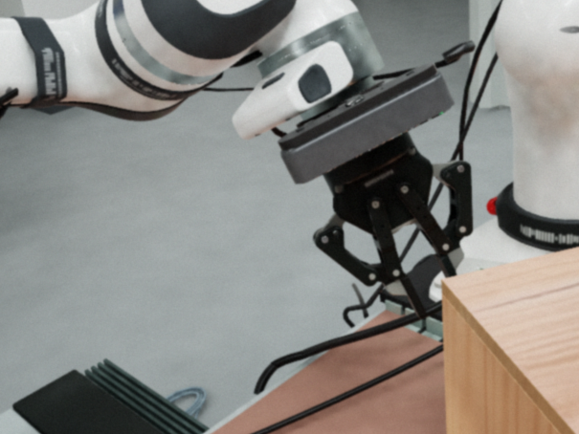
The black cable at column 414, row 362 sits 0.8 m from the camera.
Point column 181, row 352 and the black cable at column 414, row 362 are 1.5 m apart.
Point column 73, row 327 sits 2.4 m from the camera.
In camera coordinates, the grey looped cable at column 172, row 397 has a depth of 2.0 m.
